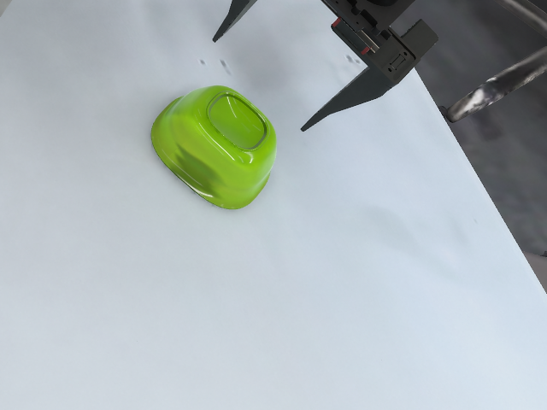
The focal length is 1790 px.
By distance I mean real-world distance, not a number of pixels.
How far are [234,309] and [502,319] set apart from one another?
266mm

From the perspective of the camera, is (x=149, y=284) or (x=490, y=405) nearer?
(x=149, y=284)

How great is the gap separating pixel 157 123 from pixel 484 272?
1.012 ft

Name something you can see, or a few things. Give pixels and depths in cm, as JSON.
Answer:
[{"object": "small green dish", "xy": [201, 133], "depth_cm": 131.5}]

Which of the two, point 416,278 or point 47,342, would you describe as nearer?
point 47,342

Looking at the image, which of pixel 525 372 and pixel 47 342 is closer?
pixel 47 342

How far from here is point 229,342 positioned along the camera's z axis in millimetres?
1258

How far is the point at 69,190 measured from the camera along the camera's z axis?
49.55 inches

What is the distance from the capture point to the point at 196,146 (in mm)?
1316

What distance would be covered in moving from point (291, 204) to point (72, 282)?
0.765ft

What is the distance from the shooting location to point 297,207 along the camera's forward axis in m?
1.383

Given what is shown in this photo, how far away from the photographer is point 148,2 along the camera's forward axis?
1427mm

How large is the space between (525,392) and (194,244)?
0.984 ft

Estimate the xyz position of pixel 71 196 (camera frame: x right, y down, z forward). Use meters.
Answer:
(-0.142, -0.006, 1.256)

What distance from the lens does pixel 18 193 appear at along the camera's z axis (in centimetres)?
123.0

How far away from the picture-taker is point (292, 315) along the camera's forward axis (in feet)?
4.295

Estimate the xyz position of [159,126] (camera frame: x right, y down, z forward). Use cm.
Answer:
(-8.5, -5.8, 133.5)

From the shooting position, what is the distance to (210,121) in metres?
1.320
